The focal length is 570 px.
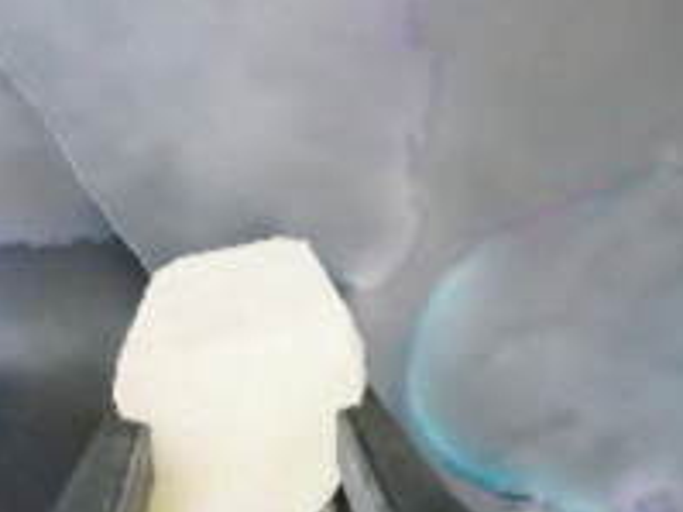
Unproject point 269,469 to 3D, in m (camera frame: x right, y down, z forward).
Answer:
(-0.012, 0.032, 0.084)

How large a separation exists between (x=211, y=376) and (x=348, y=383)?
20 millimetres

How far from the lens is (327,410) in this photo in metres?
0.083

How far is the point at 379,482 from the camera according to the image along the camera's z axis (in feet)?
0.231

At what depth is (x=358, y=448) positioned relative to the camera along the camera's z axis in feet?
0.250

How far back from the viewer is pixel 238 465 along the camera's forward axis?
0.083m

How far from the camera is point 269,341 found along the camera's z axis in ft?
0.264

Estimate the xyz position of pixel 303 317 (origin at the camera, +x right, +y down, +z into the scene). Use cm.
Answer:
(-0.7, 1.0, 8.3)

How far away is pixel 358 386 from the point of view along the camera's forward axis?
85mm

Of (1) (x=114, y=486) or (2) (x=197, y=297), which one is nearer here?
(1) (x=114, y=486)

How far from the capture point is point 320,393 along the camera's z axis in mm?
82

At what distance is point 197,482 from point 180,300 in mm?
30

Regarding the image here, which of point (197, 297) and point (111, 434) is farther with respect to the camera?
point (197, 297)

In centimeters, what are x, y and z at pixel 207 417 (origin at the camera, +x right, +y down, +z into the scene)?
(-2.0, 2.4, 8.0)

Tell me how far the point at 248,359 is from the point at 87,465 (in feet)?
0.084

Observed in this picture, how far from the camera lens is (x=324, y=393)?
8.2 centimetres

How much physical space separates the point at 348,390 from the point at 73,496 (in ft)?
0.130

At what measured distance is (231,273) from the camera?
0.350ft

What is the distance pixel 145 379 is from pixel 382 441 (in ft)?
0.109
